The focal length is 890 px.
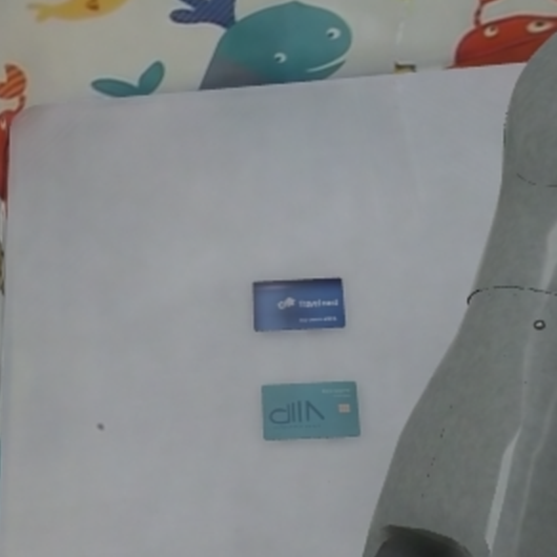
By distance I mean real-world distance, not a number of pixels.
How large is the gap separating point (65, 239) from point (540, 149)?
1.734 feet

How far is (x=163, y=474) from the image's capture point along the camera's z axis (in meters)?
0.757

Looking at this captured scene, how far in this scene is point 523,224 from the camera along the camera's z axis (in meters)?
0.497

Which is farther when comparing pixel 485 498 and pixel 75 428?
pixel 75 428

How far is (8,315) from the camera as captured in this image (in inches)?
33.25

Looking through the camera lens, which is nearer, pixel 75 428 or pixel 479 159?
pixel 75 428

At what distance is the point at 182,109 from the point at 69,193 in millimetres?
155

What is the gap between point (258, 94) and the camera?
987 mm

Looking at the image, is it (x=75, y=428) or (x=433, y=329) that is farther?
(x=433, y=329)

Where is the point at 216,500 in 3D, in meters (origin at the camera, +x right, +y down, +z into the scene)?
(-0.053, 0.191, 0.744)

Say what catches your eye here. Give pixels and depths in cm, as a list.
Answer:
- teal card [287, 407]: 78.8 cm
- blue card [304, 309]: 84.1 cm

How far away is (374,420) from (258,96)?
0.392 metres

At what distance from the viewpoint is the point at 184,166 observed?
937 millimetres

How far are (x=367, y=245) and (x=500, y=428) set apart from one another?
45.5 centimetres

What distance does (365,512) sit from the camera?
2.421ft

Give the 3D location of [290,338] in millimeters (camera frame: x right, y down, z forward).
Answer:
(11, 56, 828)

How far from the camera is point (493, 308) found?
0.484 meters

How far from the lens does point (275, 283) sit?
2.813 ft
